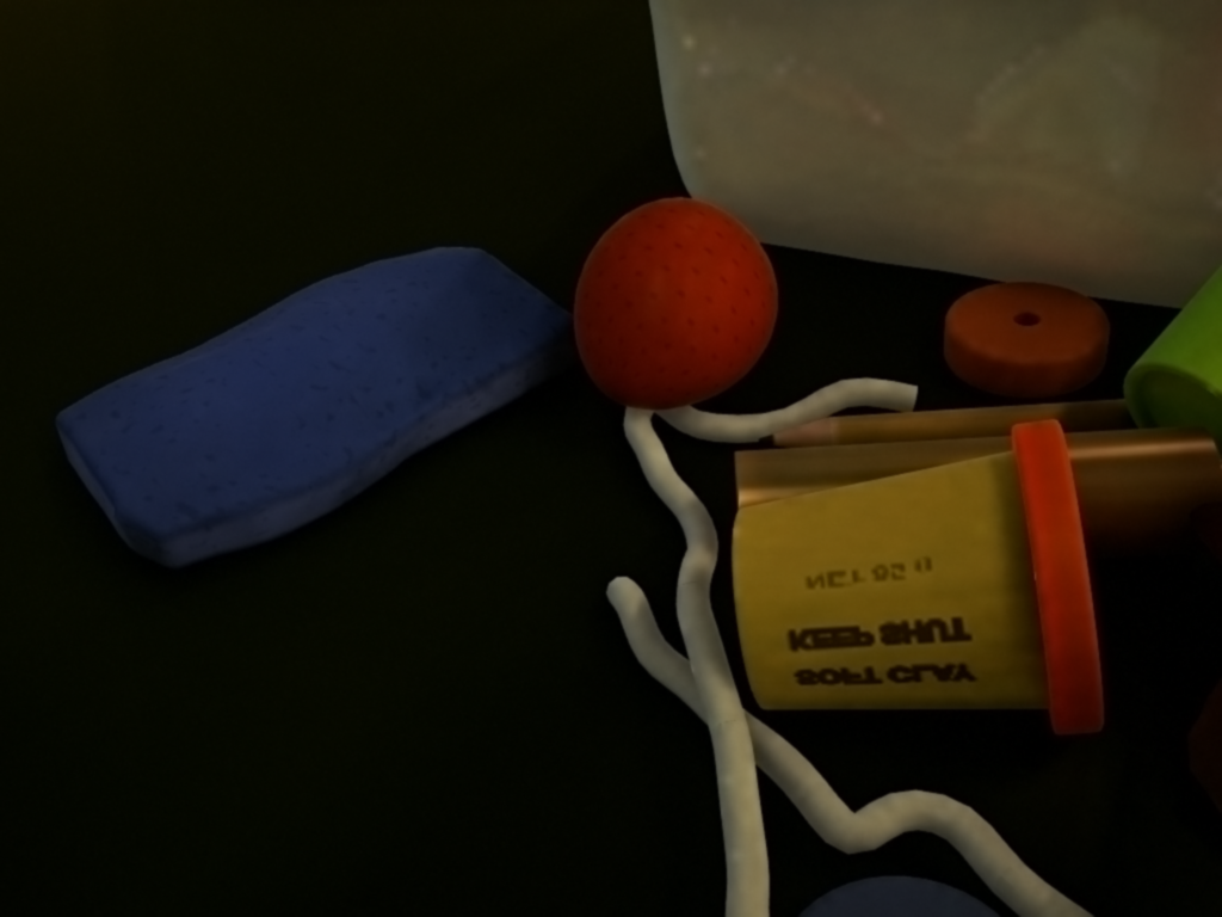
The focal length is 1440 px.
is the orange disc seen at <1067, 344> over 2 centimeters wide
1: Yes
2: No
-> 1
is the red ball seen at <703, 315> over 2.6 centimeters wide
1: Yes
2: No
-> 1
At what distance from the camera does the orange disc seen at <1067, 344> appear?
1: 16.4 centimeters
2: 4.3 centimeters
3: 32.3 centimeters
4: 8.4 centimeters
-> 3
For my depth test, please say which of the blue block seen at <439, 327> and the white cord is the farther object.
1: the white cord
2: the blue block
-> 2
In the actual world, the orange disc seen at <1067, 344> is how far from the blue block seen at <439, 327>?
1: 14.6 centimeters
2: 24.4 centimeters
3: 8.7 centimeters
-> 1
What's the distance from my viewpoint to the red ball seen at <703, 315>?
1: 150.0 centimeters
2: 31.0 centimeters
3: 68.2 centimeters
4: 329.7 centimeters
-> 2
